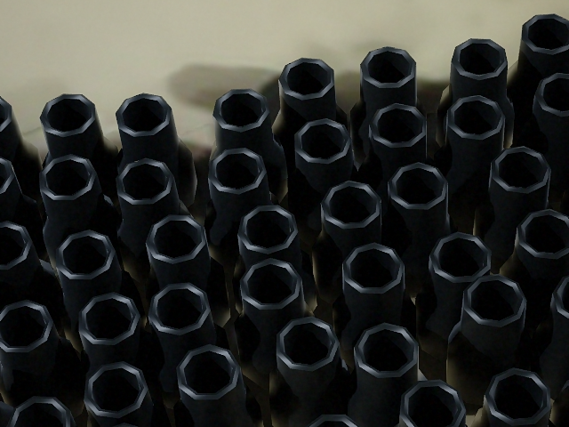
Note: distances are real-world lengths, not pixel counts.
The Euclidean distance from pixel (422, 286) to pixel (20, 143) measures 13.9 centimetres.
Going straight from pixel (556, 289) to pixel (175, 242) covers 11.7 centimetres.
As far as I can tell, pixel (422, 286) is 45.7 centimetres from the camera.
